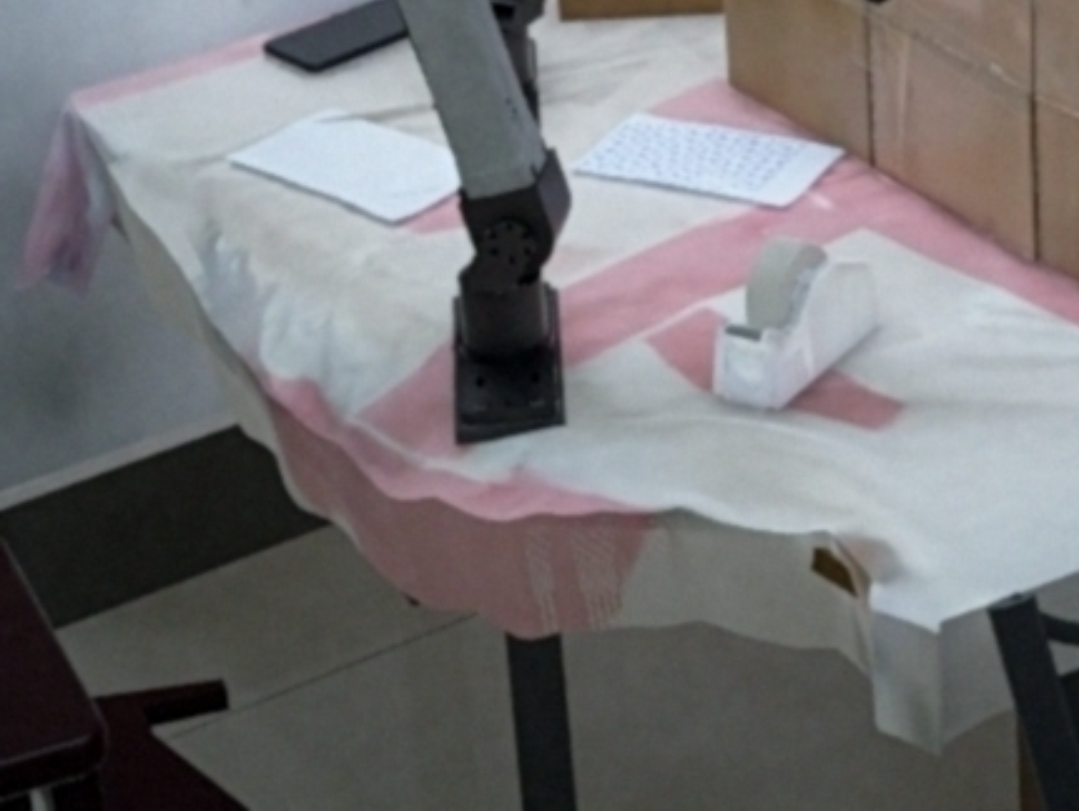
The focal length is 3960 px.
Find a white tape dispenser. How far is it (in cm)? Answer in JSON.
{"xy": [816, 292], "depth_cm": 284.0}
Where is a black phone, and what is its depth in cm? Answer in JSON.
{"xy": [347, 28], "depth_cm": 345.8}
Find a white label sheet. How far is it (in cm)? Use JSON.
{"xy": [691, 149], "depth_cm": 320.9}
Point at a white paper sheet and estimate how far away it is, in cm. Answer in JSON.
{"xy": [342, 171], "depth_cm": 320.4}
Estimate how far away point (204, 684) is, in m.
3.130
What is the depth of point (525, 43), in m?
3.291
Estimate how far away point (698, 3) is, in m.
3.460
